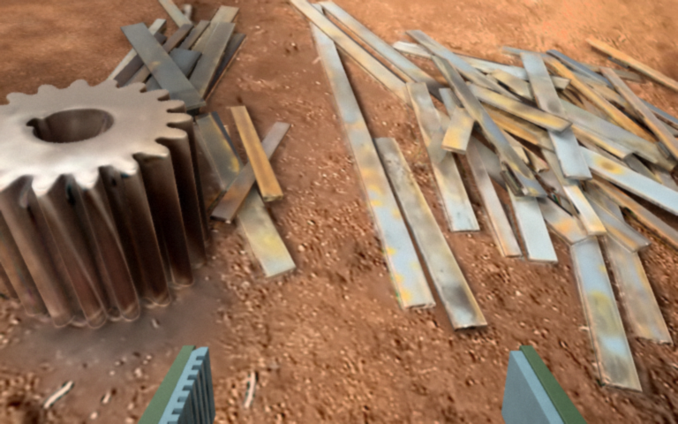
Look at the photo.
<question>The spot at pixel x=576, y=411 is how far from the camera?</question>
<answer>11.3 cm</answer>
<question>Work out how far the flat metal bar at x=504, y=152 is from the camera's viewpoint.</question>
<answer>59.7 cm</answer>
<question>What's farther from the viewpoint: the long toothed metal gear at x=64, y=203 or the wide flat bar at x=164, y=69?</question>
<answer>The wide flat bar</answer>
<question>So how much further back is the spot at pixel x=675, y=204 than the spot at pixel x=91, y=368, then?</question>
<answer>18.0 cm</answer>
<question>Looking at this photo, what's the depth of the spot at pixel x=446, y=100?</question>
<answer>71.0 cm</answer>
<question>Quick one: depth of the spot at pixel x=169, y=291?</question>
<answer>42.3 cm</answer>
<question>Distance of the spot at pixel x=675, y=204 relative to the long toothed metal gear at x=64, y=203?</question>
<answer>61.7 cm</answer>
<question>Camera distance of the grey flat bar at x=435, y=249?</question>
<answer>49.9 cm</answer>
